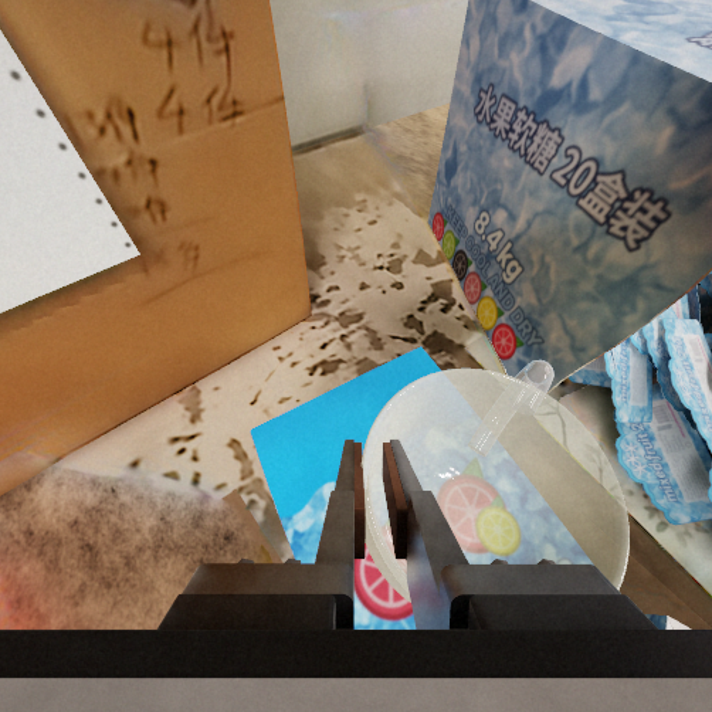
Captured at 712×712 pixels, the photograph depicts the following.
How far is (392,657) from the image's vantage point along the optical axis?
0.04 m

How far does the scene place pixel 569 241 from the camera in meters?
0.36

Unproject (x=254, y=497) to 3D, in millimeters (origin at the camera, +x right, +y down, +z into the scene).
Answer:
(-115, 160, 386)

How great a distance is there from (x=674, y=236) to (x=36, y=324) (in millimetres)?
531

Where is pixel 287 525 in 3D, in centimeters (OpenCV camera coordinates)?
(-4.1, 10.1, 20.2)

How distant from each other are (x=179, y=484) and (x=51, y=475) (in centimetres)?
15.3

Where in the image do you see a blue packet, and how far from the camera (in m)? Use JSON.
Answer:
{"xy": [634, 370], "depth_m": 0.377}

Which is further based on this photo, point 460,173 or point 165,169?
point 460,173

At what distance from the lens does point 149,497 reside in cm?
38.5

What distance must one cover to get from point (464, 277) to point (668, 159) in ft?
0.94

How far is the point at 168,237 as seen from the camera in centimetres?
30.3

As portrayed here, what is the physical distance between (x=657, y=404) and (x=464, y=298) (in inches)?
11.13

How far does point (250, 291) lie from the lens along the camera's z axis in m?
0.41

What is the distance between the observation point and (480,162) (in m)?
0.48

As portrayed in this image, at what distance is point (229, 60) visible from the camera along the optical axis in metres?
0.25

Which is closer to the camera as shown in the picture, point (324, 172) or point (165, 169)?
point (165, 169)

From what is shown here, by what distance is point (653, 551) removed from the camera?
1.178 ft

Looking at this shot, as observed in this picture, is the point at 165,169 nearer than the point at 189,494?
Yes
